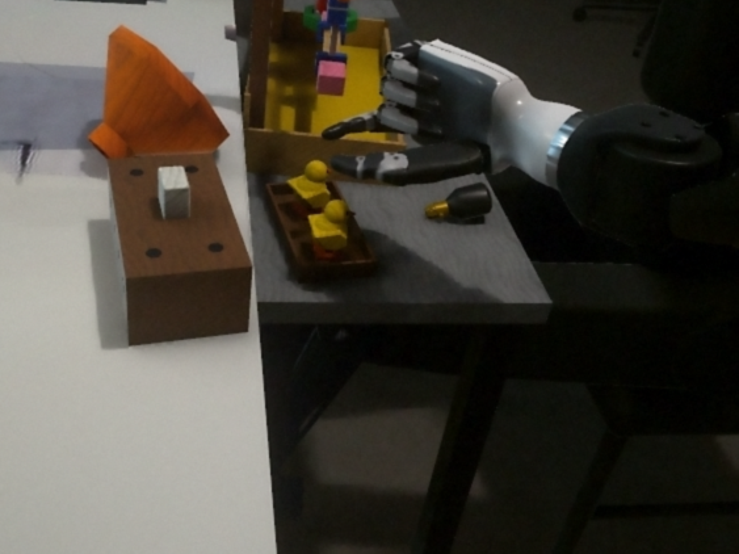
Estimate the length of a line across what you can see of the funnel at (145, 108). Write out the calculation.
Real span ≈ 8.8 cm
Edges: (101, 153), (182, 72)
Span in pixels = sqrt((182 - 101)^2 + (153 - 72)^2) = 115 px
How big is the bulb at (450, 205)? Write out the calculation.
Real span ≈ 5.9 cm
Edges: (425, 212), (490, 196)
Span in pixels = sqrt((490 - 425)^2 + (212 - 196)^2) = 67 px
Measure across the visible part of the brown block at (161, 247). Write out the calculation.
Real span ≈ 7.5 cm
Edges: (115, 253), (242, 237)
Span in pixels = sqrt((242 - 115)^2 + (253 - 237)^2) = 128 px
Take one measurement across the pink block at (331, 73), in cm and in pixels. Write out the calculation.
Real span ≈ 3.2 cm
Edges: (329, 95), (333, 61)
Span in pixels = sqrt((333 - 329)^2 + (95 - 61)^2) = 34 px
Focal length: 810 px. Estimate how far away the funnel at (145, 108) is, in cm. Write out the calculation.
Depth = focal length * real span / span in pixels = 810 * 8.8 / 115 = 62.0 cm
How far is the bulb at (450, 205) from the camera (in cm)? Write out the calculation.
Depth = focal length * real span / span in pixels = 810 * 5.9 / 67 = 71.3 cm
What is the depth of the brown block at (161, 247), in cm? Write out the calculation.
Depth = focal length * real span / span in pixels = 810 * 7.5 / 128 = 47.5 cm
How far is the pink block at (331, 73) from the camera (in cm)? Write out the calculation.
Depth = focal length * real span / span in pixels = 810 * 3.2 / 34 = 76.2 cm
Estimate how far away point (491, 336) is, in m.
0.684
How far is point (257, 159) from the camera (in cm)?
75.6
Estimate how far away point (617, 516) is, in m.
1.084
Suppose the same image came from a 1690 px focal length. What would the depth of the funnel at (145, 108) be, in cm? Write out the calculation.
Depth = focal length * real span / span in pixels = 1690 * 8.8 / 115 = 129.3 cm
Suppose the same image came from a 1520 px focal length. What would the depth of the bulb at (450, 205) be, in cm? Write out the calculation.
Depth = focal length * real span / span in pixels = 1520 * 5.9 / 67 = 133.9 cm
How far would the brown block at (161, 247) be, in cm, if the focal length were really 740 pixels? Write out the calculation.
Depth = focal length * real span / span in pixels = 740 * 7.5 / 128 = 43.4 cm
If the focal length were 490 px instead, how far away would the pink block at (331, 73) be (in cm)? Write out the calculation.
Depth = focal length * real span / span in pixels = 490 * 3.2 / 34 = 46.1 cm
